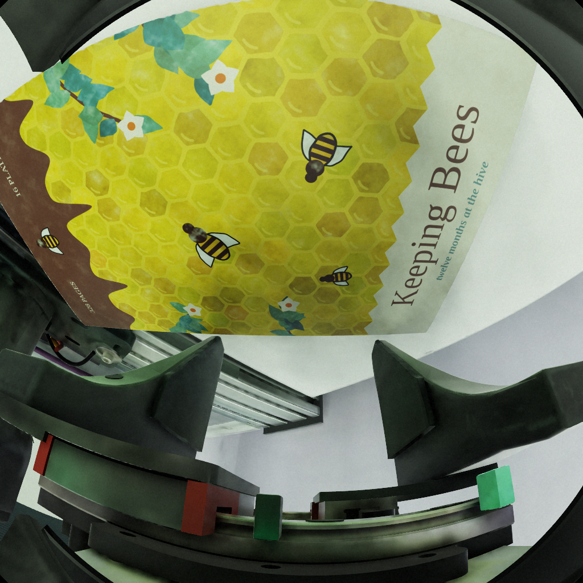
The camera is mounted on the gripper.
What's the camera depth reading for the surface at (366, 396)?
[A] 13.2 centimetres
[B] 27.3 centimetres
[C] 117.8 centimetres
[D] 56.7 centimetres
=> [B] 27.3 centimetres
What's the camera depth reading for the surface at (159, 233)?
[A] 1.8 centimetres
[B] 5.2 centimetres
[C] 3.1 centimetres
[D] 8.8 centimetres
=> [D] 8.8 centimetres
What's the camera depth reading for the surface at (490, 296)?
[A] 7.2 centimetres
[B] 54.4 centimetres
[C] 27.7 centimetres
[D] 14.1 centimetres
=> [D] 14.1 centimetres
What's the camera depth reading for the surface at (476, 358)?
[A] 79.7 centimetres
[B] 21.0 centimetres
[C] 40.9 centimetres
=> [B] 21.0 centimetres
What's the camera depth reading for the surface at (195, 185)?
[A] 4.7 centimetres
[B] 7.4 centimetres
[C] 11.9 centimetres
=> [B] 7.4 centimetres
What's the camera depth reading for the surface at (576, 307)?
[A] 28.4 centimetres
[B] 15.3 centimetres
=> [B] 15.3 centimetres
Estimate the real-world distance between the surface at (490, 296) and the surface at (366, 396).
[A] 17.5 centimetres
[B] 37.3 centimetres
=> [A] 17.5 centimetres
